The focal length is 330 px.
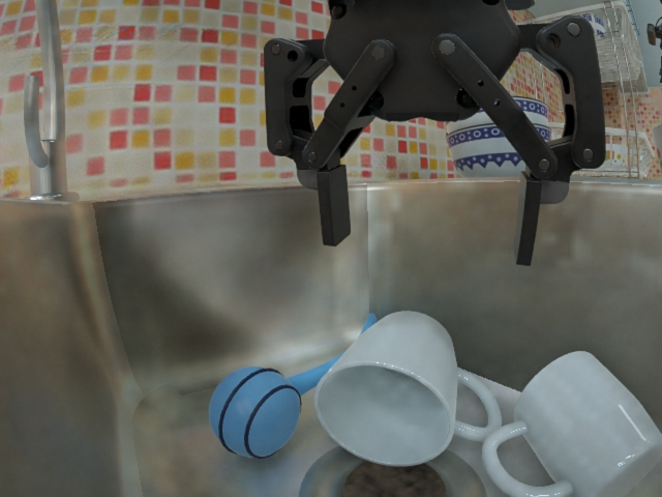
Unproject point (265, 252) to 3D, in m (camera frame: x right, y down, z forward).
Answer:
(-0.059, 0.003, 0.295)

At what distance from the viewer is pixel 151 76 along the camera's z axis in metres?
0.289

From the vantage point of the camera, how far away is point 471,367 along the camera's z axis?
25.0cm

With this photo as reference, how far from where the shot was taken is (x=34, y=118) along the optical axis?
0.139 metres

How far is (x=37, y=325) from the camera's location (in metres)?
0.083

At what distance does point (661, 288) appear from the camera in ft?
0.414

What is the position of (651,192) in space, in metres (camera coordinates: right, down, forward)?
(0.190, -0.033, 0.130)

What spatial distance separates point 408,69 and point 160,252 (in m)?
0.224

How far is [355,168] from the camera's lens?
1.487 feet

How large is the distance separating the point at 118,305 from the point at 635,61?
1173 millimetres

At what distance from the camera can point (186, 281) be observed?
258 mm

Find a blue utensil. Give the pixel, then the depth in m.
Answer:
(248, 400), 0.166 m

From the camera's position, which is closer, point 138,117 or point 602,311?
point 602,311

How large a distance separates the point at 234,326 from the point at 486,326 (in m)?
0.214

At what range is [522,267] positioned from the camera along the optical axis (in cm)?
21.3

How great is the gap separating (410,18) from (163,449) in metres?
0.276

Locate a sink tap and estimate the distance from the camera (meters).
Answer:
[49,154], 0.171 meters

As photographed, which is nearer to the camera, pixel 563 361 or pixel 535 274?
pixel 563 361

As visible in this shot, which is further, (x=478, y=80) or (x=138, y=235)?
(x=138, y=235)
